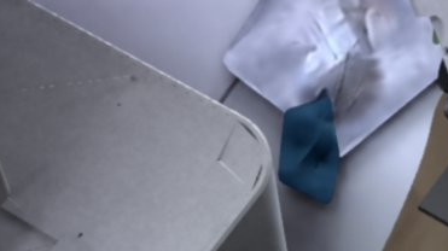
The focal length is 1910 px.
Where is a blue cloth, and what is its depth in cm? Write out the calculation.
Position in the image: (297, 164)
Endpoints: (280, 145), (339, 151)
Apparent size = sqrt((339 - 280)^2 + (151 - 145)^2) = 59 px
Physical size ≈ 5.1 cm
Distance = focal length * physical size / apparent size = 1910 * 5.1 / 59 = 165.1 cm
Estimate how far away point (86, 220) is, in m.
1.359
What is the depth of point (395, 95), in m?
1.668
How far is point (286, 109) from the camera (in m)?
1.666
